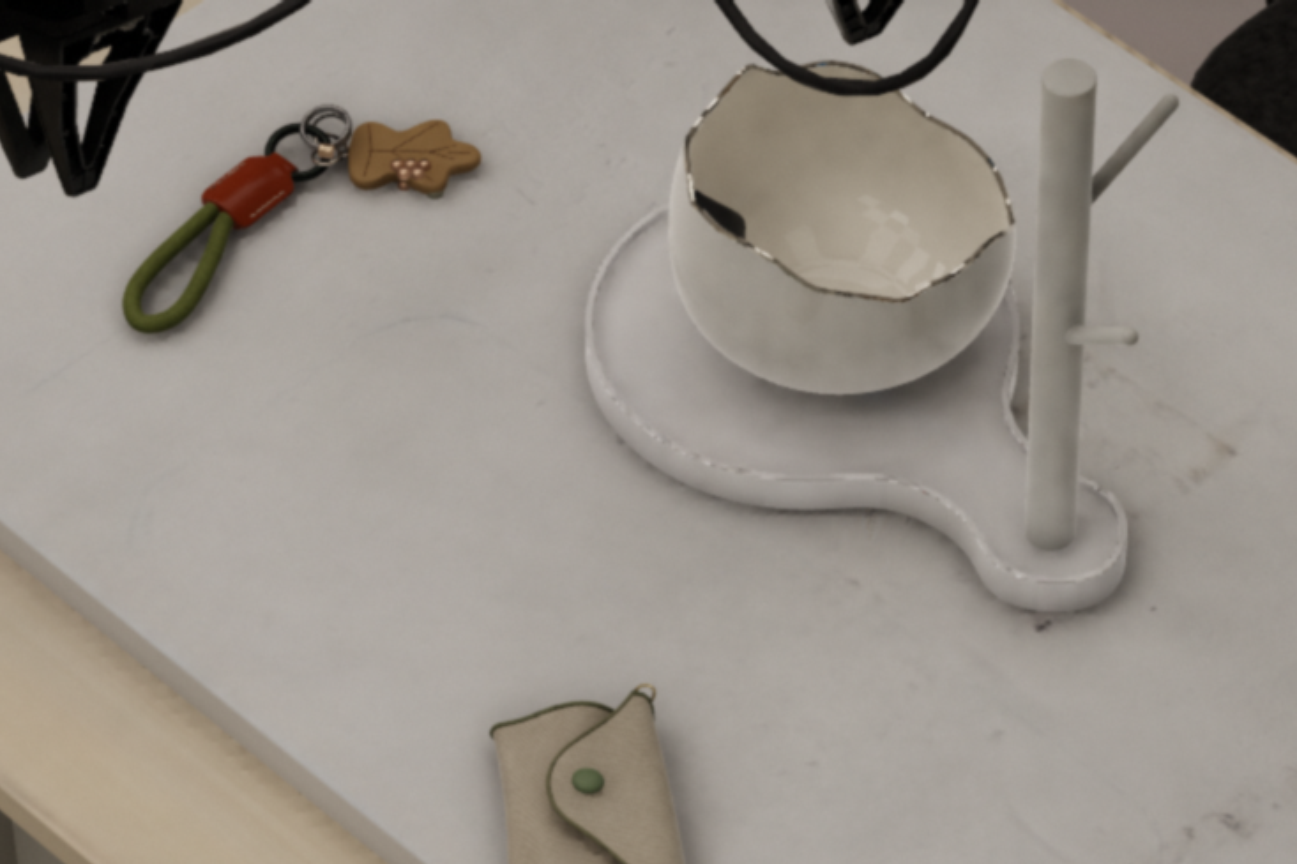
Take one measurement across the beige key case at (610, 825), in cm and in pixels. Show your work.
Actual size ≈ 6.3 cm
Opposite edges: (507, 844), (676, 814)
Size in the image = √((676 - 507)² + (844 - 814)²) = 172 px
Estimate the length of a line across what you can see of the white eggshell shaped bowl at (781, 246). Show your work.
Actual size ≈ 13.3 cm
Opposite edges: (669, 207), (1011, 270)
Size in the image = √((1011 - 669)² + (270 - 207)²) = 348 px
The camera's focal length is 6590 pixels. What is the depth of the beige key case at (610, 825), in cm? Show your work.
Depth = focal length · actual size / size in the image = 6590 · 6.3 / 172 = 241.4 cm
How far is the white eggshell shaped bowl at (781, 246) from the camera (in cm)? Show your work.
Depth = focal length · actual size / size in the image = 6590 · 13.3 / 348 = 251.9 cm
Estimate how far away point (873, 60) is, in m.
2.711
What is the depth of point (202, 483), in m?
2.553
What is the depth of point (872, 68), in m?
2.708
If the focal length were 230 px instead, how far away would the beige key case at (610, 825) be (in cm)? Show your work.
Depth = focal length · actual size / size in the image = 230 · 6.3 / 172 = 8.4 cm
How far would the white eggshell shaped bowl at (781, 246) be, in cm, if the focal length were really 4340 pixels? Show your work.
Depth = focal length · actual size / size in the image = 4340 · 13.3 / 348 = 165.9 cm
